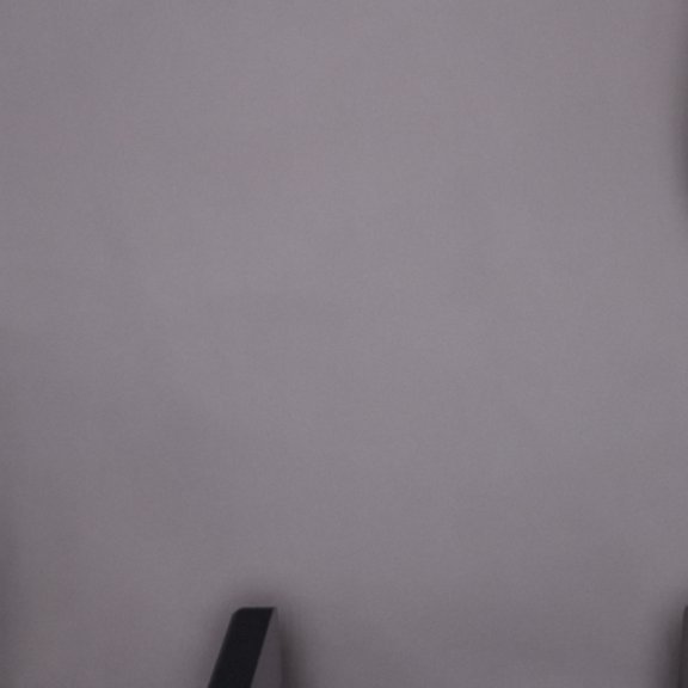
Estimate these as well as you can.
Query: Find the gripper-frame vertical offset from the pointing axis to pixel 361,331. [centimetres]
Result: 4.4 centimeters up in the wrist view.
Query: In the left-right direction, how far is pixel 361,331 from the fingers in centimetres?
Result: 1.9 centimeters left to line up with pixel 361,331.
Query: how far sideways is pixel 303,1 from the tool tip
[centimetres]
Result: Best guess: 3.0 centimeters left.
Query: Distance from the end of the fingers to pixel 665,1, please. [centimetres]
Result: Close to 11.2 centimeters.
